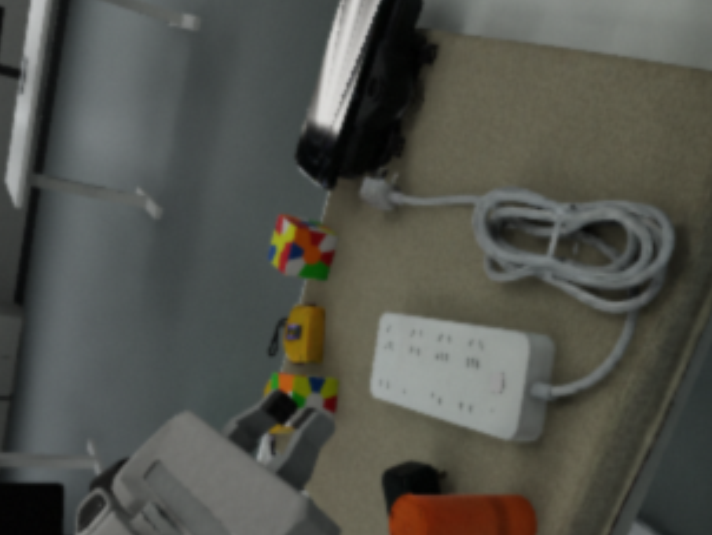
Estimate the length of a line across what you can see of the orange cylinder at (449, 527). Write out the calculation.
True size ≈ 11.4 cm
Endpoints: (389, 527), (537, 527)
Size in pixels = 537 − 389 = 148 px
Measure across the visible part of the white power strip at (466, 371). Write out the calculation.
True size ≈ 8.1 cm
Endpoints: (459, 423), (473, 325)
Size in pixels = √((473 − 459)² + (423 − 325)²) = 99 px
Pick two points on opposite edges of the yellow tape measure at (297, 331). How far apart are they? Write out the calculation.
True size ≈ 7.1 cm
Endpoints: (294, 364), (300, 304)
Size in pixels = √((300 − 294)² + (364 − 304)²) = 60 px
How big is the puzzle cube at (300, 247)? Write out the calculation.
True size ≈ 7.3 cm
Endpoints: (272, 240), (333, 256)
Size in pixels = √((333 − 272)² + (256 − 240)²) = 63 px
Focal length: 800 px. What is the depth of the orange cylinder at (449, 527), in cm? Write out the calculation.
Depth = focal length × true size / size in pixels = 800 × 11.4 / 148 = 61.6 cm
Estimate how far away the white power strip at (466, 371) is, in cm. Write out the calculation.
Depth = focal length × true size / size in pixels = 800 × 8.1 / 99 = 65.5 cm
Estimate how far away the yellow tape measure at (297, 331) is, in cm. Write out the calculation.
Depth = focal length × true size / size in pixels = 800 × 7.1 / 60 = 94.7 cm
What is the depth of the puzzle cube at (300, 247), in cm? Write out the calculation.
Depth = focal length × true size / size in pixels = 800 × 7.3 / 63 = 92.7 cm
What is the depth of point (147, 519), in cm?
46.0
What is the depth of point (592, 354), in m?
0.572
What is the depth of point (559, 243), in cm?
61.0
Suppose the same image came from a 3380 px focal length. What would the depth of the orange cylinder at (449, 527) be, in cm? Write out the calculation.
Depth = focal length × true size / size in pixels = 3380 × 11.4 / 148 = 260.4 cm
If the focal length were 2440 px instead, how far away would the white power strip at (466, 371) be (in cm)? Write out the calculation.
Depth = focal length × true size / size in pixels = 2440 × 8.1 / 99 = 199.6 cm
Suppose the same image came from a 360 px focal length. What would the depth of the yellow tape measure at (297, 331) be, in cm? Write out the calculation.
Depth = focal length × true size / size in pixels = 360 × 7.1 / 60 = 42.6 cm
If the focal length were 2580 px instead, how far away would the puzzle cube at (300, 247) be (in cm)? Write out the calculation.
Depth = focal length × true size / size in pixels = 2580 × 7.3 / 63 = 299.0 cm
